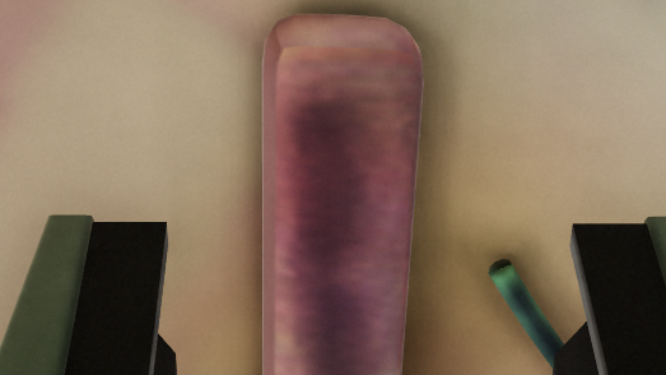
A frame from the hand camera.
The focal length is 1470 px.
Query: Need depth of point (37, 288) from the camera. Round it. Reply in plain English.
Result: The depth is 5 inches.
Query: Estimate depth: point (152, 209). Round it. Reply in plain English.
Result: Depth: 7 inches.
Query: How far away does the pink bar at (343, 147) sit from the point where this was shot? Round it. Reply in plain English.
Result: Roughly 7 inches from the viewpoint.
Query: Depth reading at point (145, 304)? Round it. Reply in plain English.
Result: I'd estimate 5 inches.
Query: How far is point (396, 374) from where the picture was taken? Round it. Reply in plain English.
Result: Its depth is about 8 inches.
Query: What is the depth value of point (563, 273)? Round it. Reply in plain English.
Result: Somewhere near 8 inches.
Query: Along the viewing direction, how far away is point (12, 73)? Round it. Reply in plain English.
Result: That's 7 inches.
